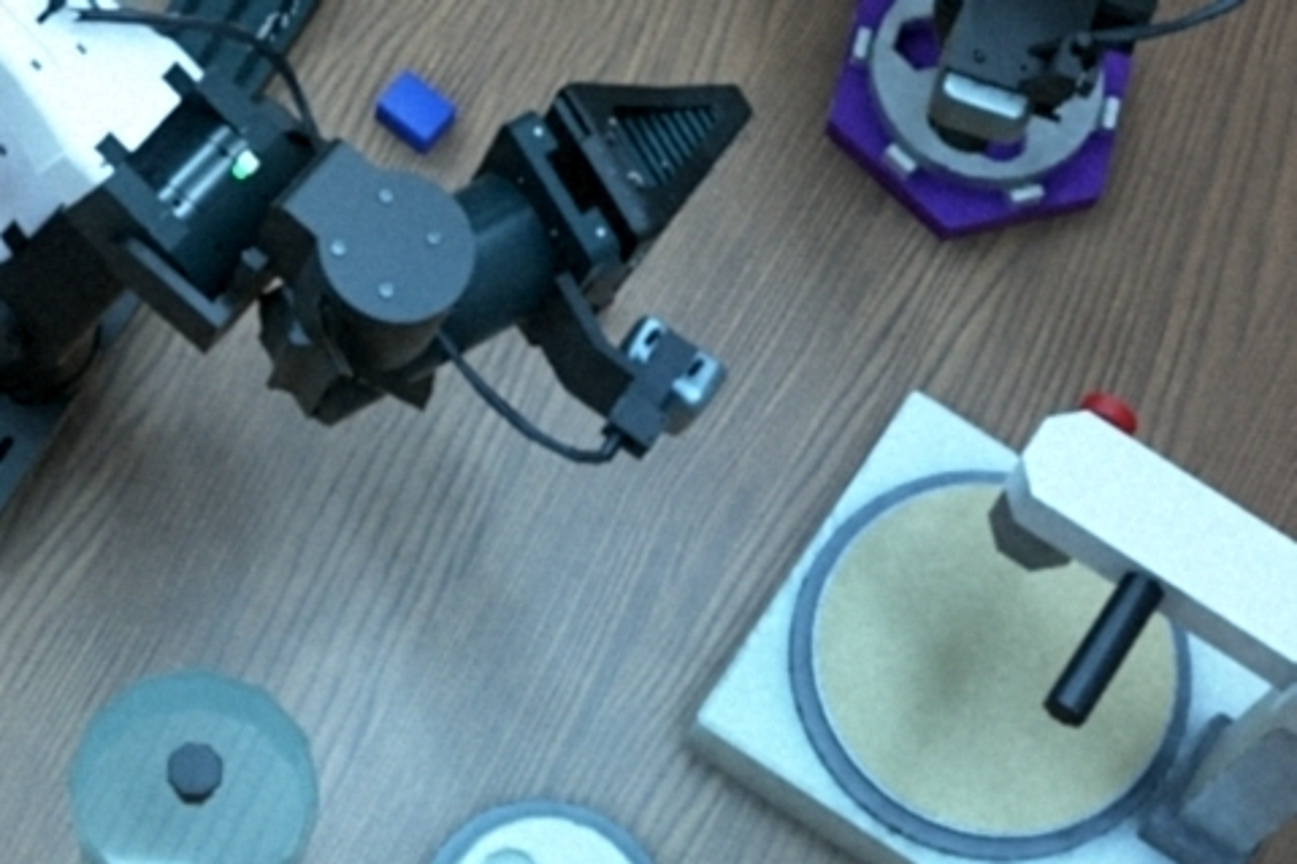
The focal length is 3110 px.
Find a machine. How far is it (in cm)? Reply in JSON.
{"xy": [959, 675], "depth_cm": 143.0}
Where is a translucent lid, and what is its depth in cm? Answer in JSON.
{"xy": [242, 775], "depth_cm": 139.3}
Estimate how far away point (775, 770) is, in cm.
142.8
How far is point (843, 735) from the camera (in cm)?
141.8
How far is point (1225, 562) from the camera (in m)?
1.235
